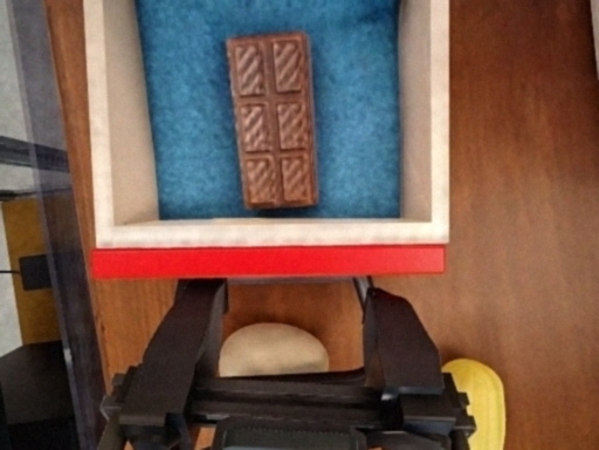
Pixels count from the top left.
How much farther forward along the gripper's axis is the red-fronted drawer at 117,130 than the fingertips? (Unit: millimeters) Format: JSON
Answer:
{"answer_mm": 22}
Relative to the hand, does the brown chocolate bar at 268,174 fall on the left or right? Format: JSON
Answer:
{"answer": "left"}
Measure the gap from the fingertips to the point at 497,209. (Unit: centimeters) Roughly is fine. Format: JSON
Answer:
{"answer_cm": 13}
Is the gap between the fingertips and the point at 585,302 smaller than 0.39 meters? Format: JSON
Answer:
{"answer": true}
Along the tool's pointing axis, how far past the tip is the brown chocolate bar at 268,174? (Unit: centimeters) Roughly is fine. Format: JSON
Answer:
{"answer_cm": 3}
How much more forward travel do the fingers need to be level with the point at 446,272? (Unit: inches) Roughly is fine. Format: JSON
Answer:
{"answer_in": 2}
